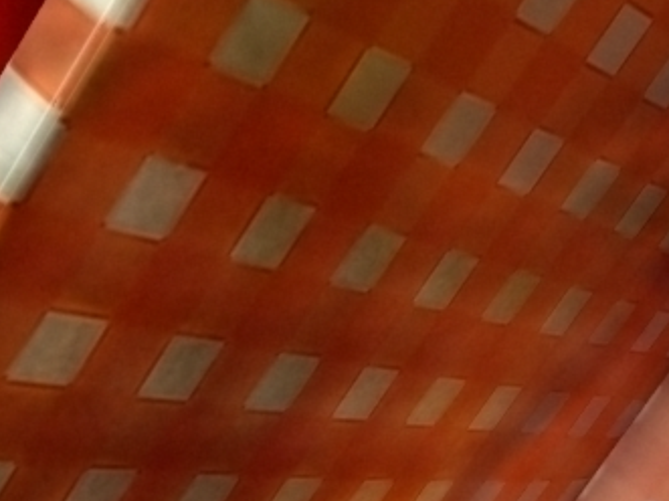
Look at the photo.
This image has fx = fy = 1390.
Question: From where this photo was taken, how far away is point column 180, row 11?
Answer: It's 7.0 cm away.

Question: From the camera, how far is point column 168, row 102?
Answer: The depth is 7.3 cm.

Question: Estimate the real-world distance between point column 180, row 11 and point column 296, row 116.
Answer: Around 1.2 cm, point to point.

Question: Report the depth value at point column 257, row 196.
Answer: Roughly 8.2 cm.

